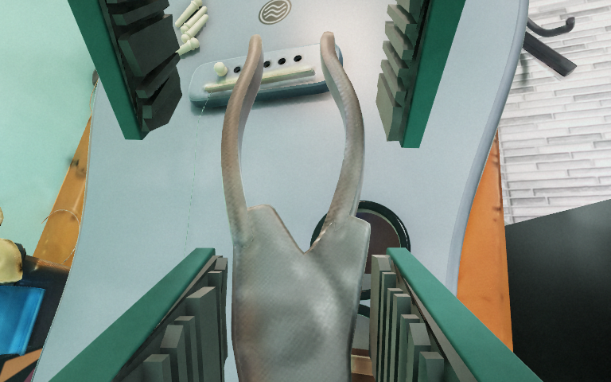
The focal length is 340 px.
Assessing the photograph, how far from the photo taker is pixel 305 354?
65 millimetres

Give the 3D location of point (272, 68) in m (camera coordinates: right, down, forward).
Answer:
(-0.021, -0.077, 0.214)

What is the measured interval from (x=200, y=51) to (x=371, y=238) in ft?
0.62

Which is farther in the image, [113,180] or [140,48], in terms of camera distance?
[113,180]

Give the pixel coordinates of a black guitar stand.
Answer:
[546,53]

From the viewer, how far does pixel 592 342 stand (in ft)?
1.31

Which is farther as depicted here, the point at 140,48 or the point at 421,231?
the point at 421,231

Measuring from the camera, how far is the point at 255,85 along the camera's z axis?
0.11 m

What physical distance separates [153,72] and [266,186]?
11.5 centimetres

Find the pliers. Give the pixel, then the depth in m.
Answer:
(297, 316), 0.068 m

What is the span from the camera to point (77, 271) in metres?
0.21

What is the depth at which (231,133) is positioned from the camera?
0.304 feet

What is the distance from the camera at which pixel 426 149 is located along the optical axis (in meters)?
0.17

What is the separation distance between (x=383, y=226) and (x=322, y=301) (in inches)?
7.29

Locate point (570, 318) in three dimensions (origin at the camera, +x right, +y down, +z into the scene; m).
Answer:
(0.326, 0.157, 0.415)

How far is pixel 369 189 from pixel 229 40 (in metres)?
0.16

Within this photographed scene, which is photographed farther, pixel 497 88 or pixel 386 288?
pixel 497 88

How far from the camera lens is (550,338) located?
0.41 meters

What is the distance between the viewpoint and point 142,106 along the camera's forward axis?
0.08 m

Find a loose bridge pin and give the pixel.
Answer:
(192,32)
